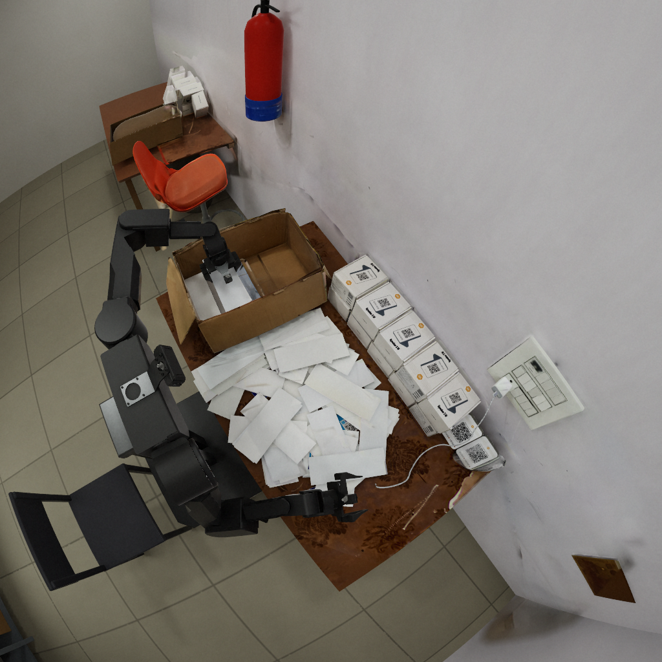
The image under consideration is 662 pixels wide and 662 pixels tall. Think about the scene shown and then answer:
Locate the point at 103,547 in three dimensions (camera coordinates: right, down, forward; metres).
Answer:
(-1.029, 0.977, 1.025)

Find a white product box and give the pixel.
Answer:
(356, 282)

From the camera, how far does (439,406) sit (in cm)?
101.4

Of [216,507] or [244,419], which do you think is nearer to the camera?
[216,507]

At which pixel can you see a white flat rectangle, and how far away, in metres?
(322, 349), 1.219 metres

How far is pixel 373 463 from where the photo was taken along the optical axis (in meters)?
1.067

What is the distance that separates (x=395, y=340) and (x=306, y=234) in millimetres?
690

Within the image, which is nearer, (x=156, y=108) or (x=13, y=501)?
(x=13, y=501)

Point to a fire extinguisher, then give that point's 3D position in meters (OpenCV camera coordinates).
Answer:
(269,55), at (-0.229, -1.020, 0.922)

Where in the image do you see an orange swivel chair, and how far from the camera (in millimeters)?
(181, 191), 1528 millimeters

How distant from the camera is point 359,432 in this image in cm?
112.5

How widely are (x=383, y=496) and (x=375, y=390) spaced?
38.6 cm

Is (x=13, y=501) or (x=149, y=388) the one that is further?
(x=13, y=501)

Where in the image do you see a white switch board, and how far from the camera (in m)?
(563, 402), 0.722 m

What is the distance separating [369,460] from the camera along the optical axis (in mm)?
1071

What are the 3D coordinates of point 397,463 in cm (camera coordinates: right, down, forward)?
(23.3, 46.7, 108.9)

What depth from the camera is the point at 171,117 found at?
159.3 centimetres

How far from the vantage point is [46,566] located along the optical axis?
65.9 centimetres

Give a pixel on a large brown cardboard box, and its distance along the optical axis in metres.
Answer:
(271, 256), 1.402 metres

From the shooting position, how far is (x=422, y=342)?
110.7cm

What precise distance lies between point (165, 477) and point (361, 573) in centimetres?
75.7

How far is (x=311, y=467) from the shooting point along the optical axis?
1.041 m

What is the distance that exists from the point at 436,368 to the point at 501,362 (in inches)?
9.50
